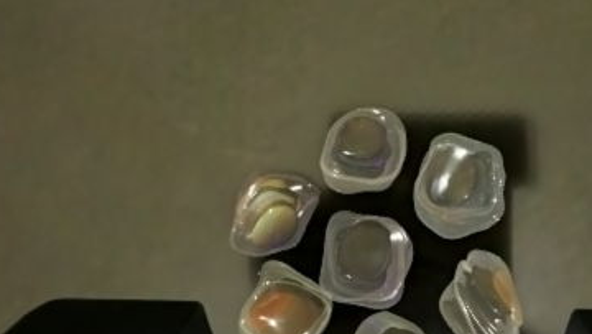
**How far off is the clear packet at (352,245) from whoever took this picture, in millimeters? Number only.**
181

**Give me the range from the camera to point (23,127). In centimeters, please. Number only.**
29.0

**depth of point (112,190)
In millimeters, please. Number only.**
260

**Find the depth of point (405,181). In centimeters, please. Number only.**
20.9

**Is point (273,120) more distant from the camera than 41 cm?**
no

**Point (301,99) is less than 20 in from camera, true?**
yes

